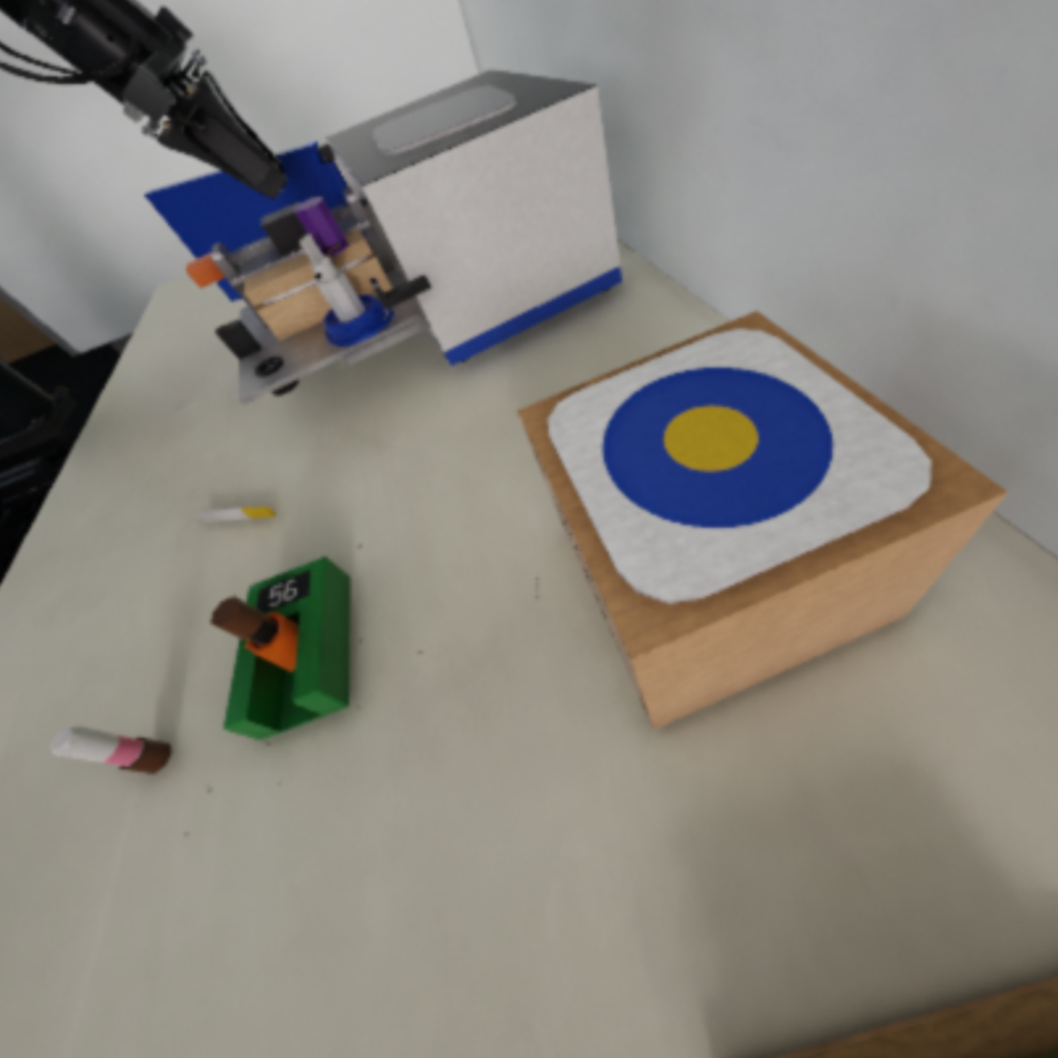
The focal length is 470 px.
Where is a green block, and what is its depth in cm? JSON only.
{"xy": [276, 678], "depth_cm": 28.3}
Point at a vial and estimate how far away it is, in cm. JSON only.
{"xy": [148, 752], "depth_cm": 26.9}
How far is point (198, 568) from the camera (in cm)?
37.7
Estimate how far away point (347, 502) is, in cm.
38.5
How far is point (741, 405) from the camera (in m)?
0.21
